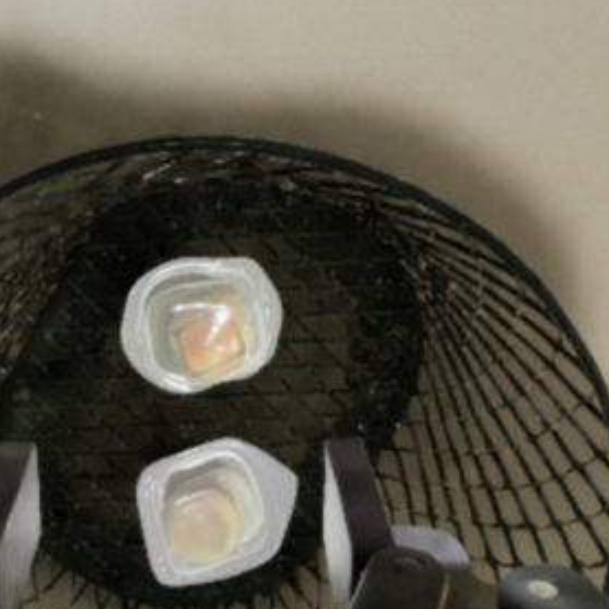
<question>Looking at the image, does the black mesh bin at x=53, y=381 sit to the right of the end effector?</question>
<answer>no</answer>
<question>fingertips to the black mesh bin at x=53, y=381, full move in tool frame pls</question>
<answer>left by 0.043 metres, down by 0.026 metres, forward by 0.100 metres</answer>
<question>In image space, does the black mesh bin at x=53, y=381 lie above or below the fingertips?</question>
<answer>above</answer>
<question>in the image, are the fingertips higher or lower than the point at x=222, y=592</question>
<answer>higher</answer>
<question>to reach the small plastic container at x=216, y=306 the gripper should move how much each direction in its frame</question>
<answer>right by 0.007 metres, up by 0.009 metres, forward by 0.071 metres</answer>
